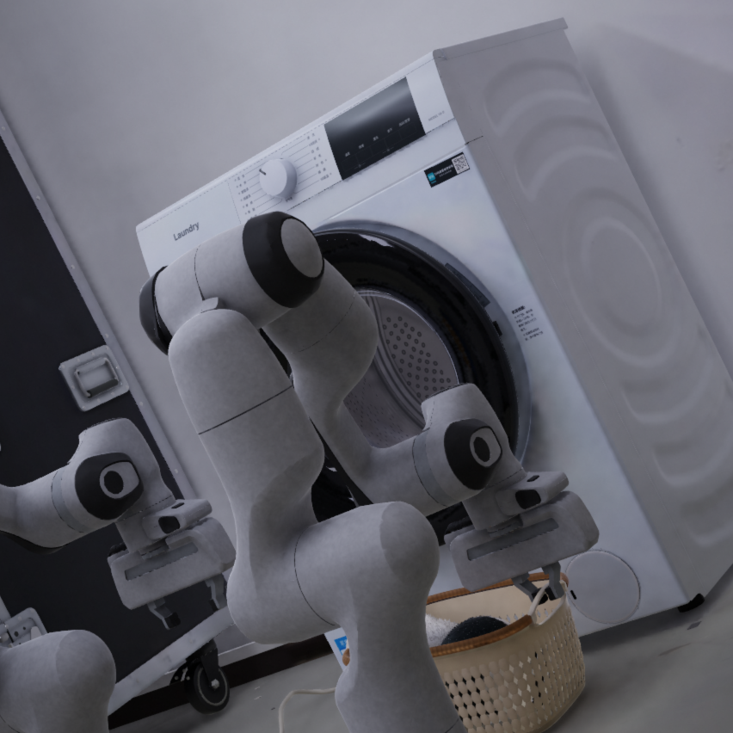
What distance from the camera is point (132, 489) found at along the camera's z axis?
2.18m

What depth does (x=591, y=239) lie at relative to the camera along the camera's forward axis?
2.38 meters

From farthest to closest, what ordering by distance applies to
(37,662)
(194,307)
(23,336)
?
(23,336) → (37,662) → (194,307)

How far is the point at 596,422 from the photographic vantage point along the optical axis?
7.228 feet

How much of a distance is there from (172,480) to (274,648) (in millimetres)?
397

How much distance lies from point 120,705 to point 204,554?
842 millimetres

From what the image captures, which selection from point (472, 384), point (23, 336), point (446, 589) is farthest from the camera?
point (23, 336)

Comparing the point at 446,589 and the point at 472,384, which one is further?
the point at 446,589

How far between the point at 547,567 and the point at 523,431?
286 mm

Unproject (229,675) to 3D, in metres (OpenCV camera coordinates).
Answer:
(-0.284, 0.641, 3.396)

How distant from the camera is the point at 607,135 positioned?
100.42 inches

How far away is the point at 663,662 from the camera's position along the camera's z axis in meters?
2.11

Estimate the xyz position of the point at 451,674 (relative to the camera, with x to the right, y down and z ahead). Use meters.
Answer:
(0.106, 0.386, 2.052)

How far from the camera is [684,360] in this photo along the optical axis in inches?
97.43

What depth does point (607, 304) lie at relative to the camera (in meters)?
2.34

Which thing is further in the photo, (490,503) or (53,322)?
(53,322)

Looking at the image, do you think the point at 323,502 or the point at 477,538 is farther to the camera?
the point at 323,502

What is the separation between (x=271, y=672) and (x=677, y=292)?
127.6 cm

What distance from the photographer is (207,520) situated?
2.22m

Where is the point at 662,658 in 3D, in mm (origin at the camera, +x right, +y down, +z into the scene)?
(386, 381, 2130)

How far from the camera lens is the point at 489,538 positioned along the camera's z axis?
2074mm

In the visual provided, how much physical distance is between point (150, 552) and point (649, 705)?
704 millimetres

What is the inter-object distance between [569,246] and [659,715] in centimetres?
70.9
